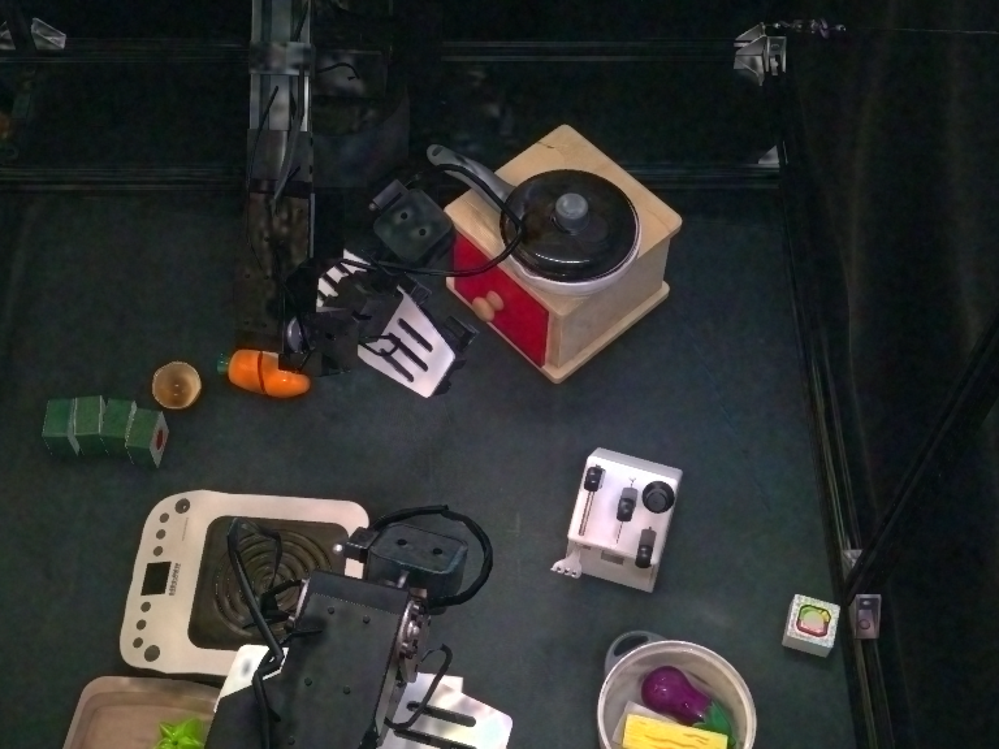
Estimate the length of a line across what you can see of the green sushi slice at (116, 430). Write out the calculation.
Actual size ≈ 5.0 cm
Edge pixels: (113, 456), (121, 399)
Apparent size = √((121 - 113)² + (456 - 399)²) = 58 px
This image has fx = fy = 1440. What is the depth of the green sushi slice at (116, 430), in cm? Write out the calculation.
Distance = focal length · actual size / apparent size = 1440 · 5.0 / 58 = 124.1 cm
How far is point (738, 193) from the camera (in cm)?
138.5
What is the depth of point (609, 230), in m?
1.167
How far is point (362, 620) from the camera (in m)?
0.626
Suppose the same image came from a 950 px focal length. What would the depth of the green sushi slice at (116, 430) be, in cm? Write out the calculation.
Distance = focal length · actual size / apparent size = 950 · 5.0 / 58 = 81.9 cm
